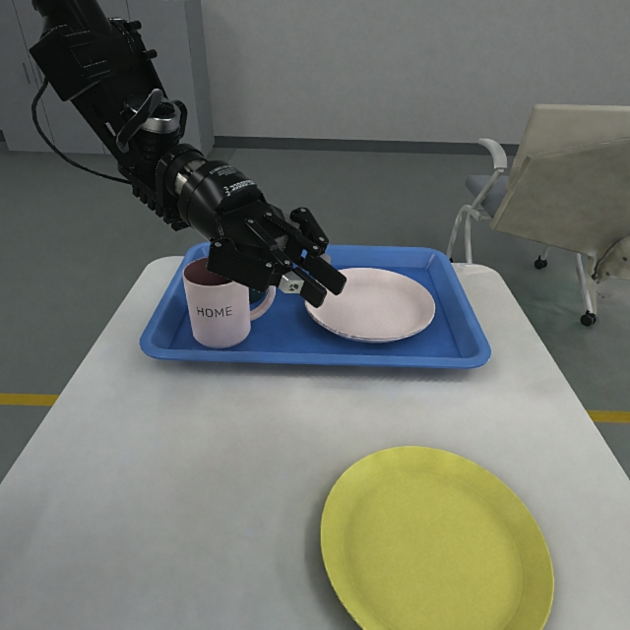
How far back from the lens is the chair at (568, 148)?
156.1 cm.
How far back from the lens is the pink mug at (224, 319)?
56.9 cm.
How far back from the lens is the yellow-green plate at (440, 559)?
37.4 cm.
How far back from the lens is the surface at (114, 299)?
205.2 cm.
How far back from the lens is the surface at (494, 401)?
53.2 cm.
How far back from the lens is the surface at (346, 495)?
41.3 cm.
